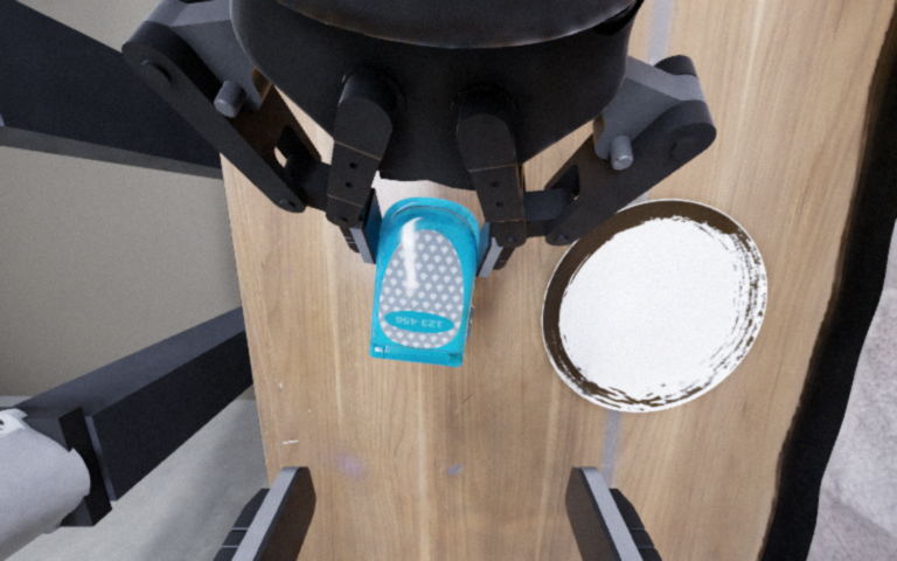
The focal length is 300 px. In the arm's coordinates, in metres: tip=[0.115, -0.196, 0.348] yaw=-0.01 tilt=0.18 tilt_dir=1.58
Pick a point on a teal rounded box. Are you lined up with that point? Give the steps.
Teal rounded box: at (421, 235)
Going straight down, the gripper lands at: (446, 287)
Offset right in the image: about -0.011 m
Offset up in the image: about 0.076 m
Image right, in the arm's axes = (cos(yaw), sin(yaw)) = (cos(-0.01), sin(-0.01)) = (1.000, -0.010)
Image up, in the arm's axes = (-sin(yaw), cos(yaw)) = (0.010, 1.000)
Move = offset right * image right + offset up * image up = -0.011 * (1.000, -0.010) + 0.076 * (0.010, 1.000) = (-0.010, 0.076) m
Target = tip + move = (0.115, -0.196) + (-0.010, 0.076) = (0.105, -0.120) m
Length of the move = sqrt((-0.010)^2 + 0.076^2) = 0.077 m
Lined up (within 0.02 m)? 0.077 >= 0.02, so no
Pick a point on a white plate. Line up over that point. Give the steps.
White plate: at (679, 331)
Going straight down, the gripper lands at: (446, 287)
Offset right in the image: about 0.288 m
Offset up in the image: about -0.054 m
Image right, in the arm's axes = (cos(yaw), sin(yaw)) = (cos(-0.01), sin(-0.01)) = (1.000, -0.010)
Image up, in the arm's axes = (-sin(yaw), cos(yaw)) = (0.010, 1.000)
Move = offset right * image right + offset up * image up = 0.288 * (1.000, -0.010) + (-0.054) * (0.010, 1.000) = (0.287, -0.057) m
Target = tip + move = (0.115, -0.196) + (0.287, -0.057) = (0.402, -0.253) m
Length of the move = sqrt(0.287^2 + (-0.057)^2) = 0.293 m
Lined up before the move (within 0.02 m)? 0.293 >= 0.02, so no
